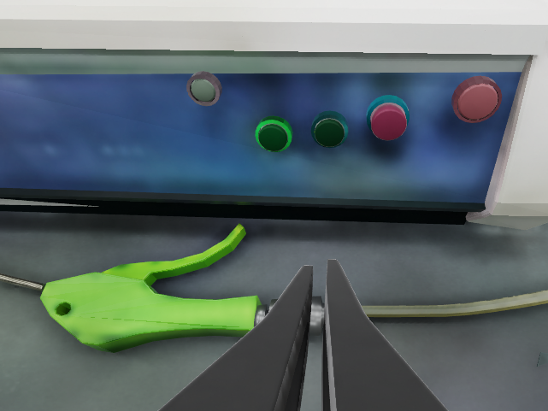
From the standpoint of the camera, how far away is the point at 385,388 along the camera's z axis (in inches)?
2.18

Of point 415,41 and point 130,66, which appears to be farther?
point 130,66

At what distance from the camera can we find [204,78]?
0.186 metres

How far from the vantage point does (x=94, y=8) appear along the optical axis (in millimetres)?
183

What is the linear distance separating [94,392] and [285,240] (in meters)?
0.147

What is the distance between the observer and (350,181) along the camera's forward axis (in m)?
0.225

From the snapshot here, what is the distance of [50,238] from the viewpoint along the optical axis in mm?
313

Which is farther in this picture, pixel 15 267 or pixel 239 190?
pixel 15 267

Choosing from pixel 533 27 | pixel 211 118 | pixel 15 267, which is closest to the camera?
pixel 533 27

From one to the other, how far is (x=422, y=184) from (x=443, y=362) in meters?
0.110

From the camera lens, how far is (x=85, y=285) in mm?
265

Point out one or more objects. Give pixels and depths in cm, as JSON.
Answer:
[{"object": "green air gun", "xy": [104, 314], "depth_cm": 25.2}, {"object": "red button", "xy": [392, 114], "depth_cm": 17.2}]

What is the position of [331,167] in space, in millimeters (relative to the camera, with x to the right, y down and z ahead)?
(34, -23, 221)

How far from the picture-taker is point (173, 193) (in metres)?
0.252

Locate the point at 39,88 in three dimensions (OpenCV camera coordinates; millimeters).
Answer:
(-121, -62, 219)

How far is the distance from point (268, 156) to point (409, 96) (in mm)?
85

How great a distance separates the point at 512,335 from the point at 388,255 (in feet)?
0.302

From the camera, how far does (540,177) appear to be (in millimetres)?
189
